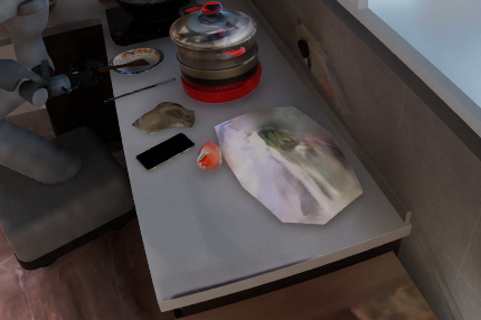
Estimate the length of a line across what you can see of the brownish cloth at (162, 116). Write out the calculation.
True size ≈ 17.7 cm
Edge pixels: (134, 122), (193, 111)
Apparent size = √((193 - 134)² + (122 - 111)²) = 60 px
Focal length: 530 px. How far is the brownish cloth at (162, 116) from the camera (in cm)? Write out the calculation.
Distance from the camera = focal length · true size / apparent size = 530 · 17.7 / 60 = 156.3 cm
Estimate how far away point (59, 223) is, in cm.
191.7
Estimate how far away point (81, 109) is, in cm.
238.7
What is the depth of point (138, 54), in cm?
185.6
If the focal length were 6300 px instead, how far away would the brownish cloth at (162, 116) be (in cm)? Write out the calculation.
Distance from the camera = focal length · true size / apparent size = 6300 · 17.7 / 60 = 1858.5 cm
